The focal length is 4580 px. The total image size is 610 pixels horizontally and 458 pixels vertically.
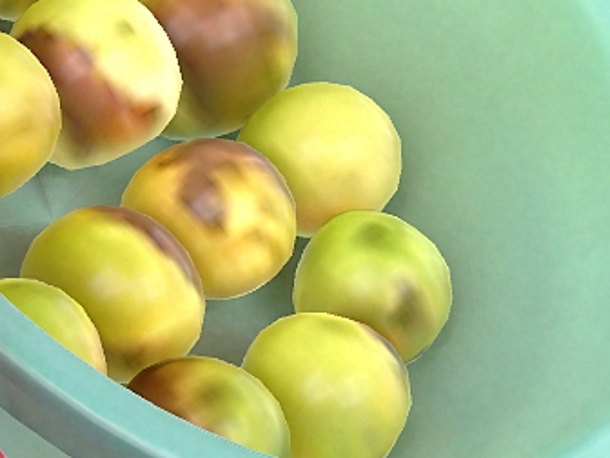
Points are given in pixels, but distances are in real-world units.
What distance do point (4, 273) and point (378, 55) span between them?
138mm

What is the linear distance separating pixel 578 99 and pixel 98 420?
235 millimetres

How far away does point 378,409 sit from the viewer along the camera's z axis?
43.14 inches

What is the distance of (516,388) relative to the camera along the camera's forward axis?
1116mm

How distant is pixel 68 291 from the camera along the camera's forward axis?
1.07 m

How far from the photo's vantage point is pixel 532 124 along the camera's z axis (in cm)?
116.6

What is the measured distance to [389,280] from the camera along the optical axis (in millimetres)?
1127

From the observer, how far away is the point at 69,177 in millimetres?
1137

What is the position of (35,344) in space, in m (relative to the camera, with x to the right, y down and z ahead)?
(-0.057, 0.024, 0.970)

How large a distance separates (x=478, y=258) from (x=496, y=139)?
0.03 m

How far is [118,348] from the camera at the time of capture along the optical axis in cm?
107.6

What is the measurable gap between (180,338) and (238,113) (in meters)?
0.09

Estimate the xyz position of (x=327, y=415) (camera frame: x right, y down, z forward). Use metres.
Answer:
(0.005, 0.044, 1.091)

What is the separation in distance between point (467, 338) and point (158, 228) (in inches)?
3.90

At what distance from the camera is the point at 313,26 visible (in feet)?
3.92

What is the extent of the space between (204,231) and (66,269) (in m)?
0.04

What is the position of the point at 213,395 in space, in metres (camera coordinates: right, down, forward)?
(-0.021, 0.039, 1.066)

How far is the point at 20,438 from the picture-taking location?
1015 mm
